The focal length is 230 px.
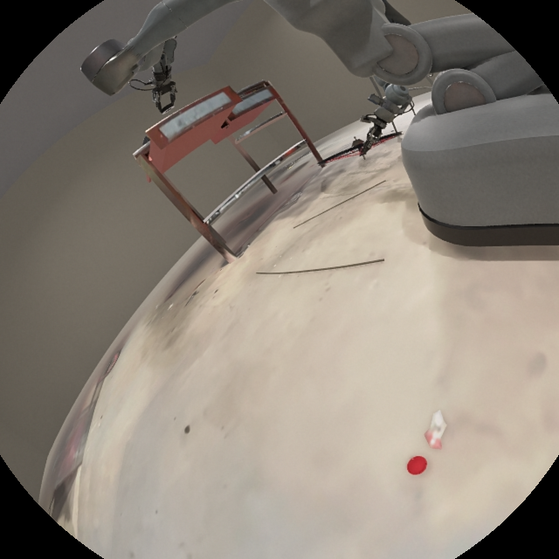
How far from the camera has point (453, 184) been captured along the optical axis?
0.901ft

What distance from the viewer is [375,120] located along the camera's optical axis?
67.5cm

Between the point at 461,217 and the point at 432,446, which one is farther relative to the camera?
the point at 461,217

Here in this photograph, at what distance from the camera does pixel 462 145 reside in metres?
0.224

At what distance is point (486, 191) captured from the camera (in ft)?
0.776

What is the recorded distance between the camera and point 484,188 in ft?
0.772

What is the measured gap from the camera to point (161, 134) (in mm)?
747

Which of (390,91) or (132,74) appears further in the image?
(390,91)

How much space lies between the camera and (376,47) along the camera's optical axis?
0.850ft

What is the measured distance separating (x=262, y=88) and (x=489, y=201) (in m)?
1.649

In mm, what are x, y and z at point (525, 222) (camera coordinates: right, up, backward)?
(410, 95, -209)

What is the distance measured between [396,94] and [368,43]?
1.457 ft

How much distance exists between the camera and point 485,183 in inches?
9.02

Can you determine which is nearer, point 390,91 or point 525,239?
point 525,239

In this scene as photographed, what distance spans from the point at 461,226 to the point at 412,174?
138 mm

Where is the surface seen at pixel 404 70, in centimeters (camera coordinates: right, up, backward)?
(25.8, 43.0, -27.3)

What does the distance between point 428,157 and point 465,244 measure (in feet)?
0.588
